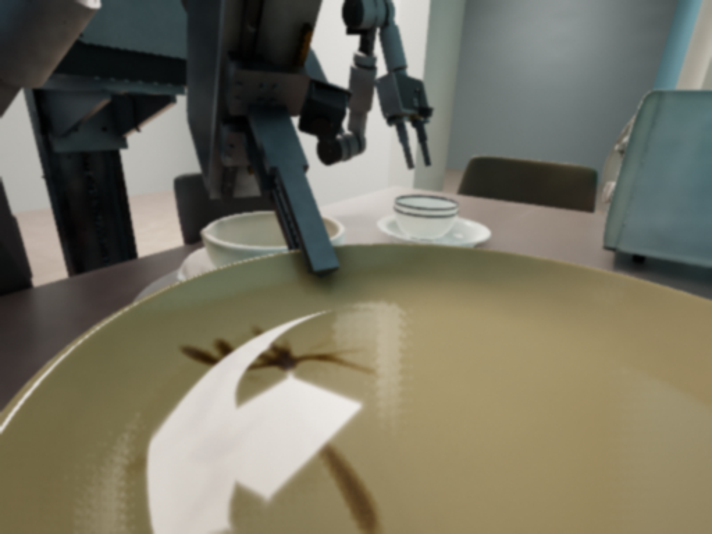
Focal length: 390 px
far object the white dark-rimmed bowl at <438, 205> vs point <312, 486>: the white dark-rimmed bowl at <438, 205>
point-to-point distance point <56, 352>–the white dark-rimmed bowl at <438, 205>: 609 millimetres
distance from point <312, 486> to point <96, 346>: 63 millimetres
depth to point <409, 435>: 94 millimetres
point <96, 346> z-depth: 97 millimetres
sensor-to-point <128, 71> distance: 611 millimetres
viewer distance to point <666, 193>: 591 millimetres
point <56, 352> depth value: 366 millimetres
